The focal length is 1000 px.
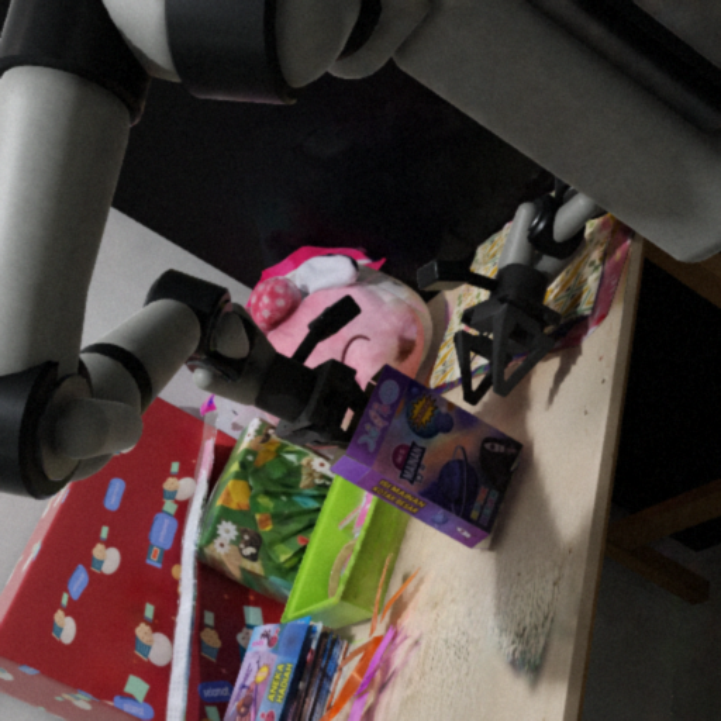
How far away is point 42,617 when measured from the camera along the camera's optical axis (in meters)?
1.140

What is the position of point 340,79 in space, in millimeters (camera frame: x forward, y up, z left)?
(1279, 358, 26)

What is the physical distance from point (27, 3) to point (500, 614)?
64.0cm

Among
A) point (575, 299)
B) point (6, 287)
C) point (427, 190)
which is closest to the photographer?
point (6, 287)

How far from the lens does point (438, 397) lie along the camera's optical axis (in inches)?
39.06

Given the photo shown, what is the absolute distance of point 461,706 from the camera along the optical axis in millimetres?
896

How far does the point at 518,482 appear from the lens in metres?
1.012

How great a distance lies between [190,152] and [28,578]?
64.3 cm

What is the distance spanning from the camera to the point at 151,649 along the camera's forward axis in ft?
3.899

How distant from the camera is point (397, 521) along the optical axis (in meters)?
1.182

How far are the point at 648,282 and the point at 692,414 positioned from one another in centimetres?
31.3

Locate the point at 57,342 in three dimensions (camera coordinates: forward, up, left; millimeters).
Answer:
(567, 10, 171)

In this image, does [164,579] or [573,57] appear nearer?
[573,57]

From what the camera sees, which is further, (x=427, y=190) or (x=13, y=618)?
(x=427, y=190)

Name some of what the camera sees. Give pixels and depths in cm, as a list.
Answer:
- purple printed cardboard box [400, 437]: 96.7 cm
- long white strip [175, 687]: 115.1 cm
- pink wrapping paper [621, 237]: 108.7 cm
- orange ribbon strips [361, 666]: 106.8 cm

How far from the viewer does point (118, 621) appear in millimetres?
1181

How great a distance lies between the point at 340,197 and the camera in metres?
1.446

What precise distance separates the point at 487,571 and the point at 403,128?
0.614m
